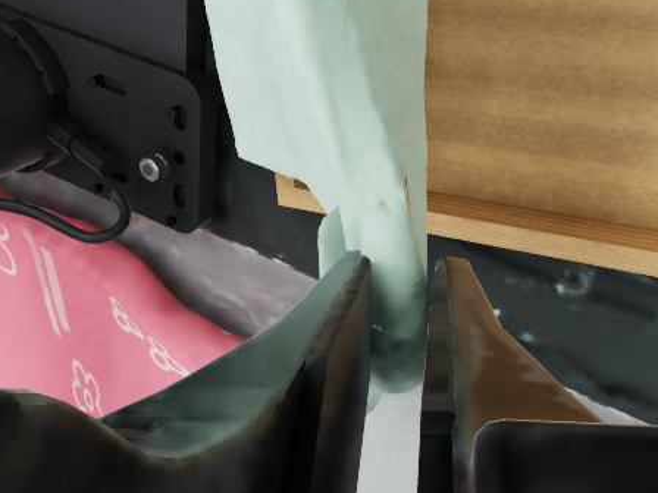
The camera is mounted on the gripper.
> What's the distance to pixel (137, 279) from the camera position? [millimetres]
around 424 millimetres
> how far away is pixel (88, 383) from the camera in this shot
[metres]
around 0.471 metres
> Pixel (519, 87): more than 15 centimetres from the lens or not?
yes
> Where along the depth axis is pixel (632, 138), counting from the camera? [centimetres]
around 27.6 centimetres
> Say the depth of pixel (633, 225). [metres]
around 0.287 metres
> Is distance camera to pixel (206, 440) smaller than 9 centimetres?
yes
